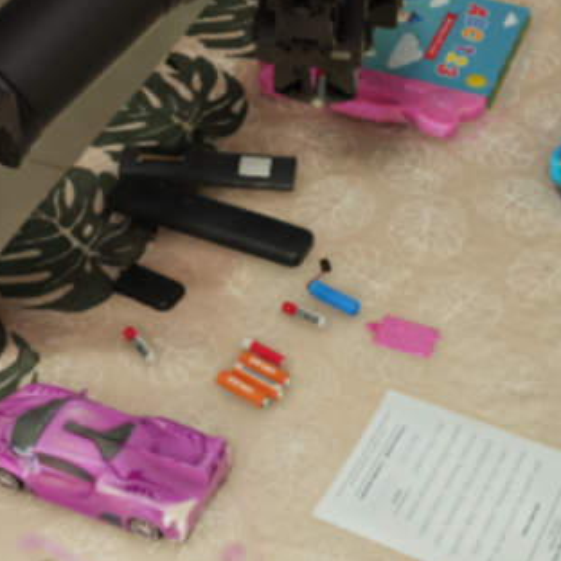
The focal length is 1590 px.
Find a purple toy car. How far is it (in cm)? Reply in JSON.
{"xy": [101, 450], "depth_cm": 127.4}
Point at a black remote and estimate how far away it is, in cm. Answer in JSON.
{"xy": [139, 155], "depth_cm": 158.9}
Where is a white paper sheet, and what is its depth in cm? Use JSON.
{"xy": [488, 475], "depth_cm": 133.6}
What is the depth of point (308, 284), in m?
1.477
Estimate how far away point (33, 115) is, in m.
0.975
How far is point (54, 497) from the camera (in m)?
1.288
